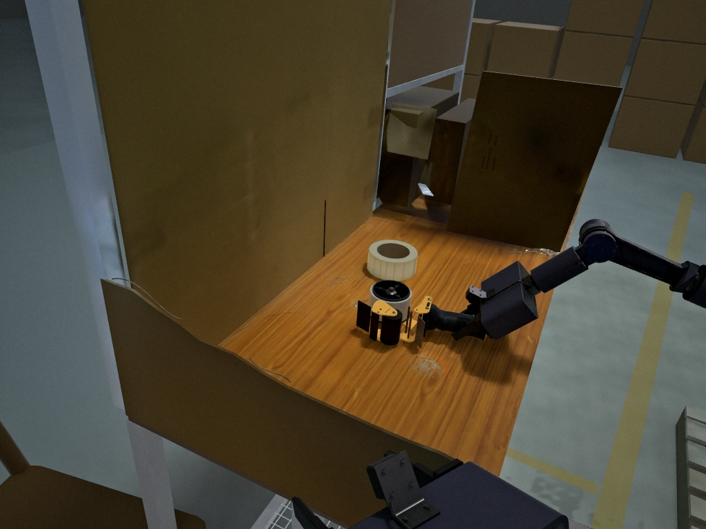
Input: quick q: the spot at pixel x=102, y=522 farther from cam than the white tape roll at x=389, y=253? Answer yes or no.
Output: No.
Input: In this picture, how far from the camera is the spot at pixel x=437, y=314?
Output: 39.0 inches or so.
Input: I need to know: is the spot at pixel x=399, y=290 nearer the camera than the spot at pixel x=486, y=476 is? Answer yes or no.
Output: No.
